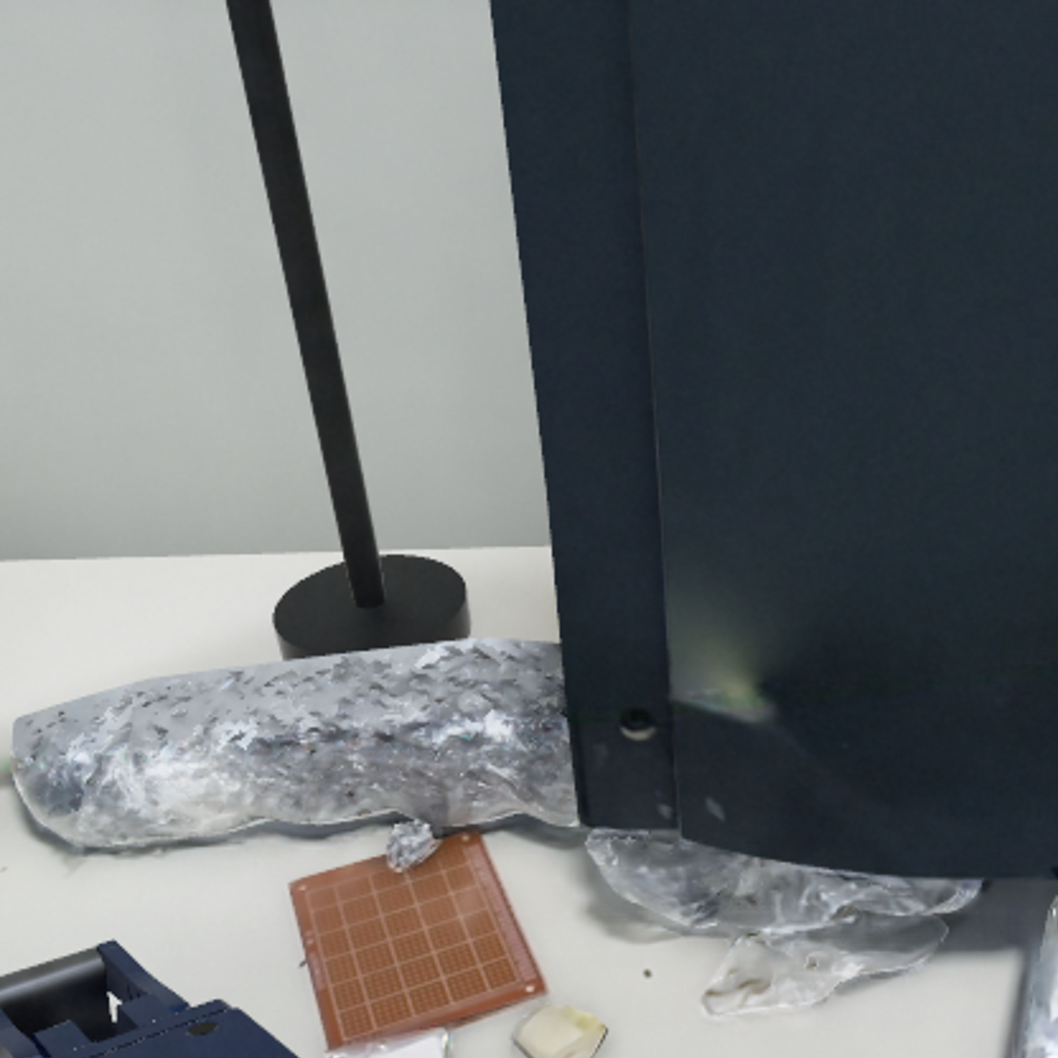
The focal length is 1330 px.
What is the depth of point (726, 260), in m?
0.334
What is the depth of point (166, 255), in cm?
65.2
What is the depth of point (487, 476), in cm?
71.3
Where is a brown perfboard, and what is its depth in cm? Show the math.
Location: (385, 929)
Edges: (307, 970), (513, 911)
Size in pixels = √((513 - 307)² + (970 - 911)²) = 214 px
True size ≈ 7.2 cm
Distance from the camera = focal length × true size / size in pixels = 1330 × 7.2 / 214 = 44.7 cm
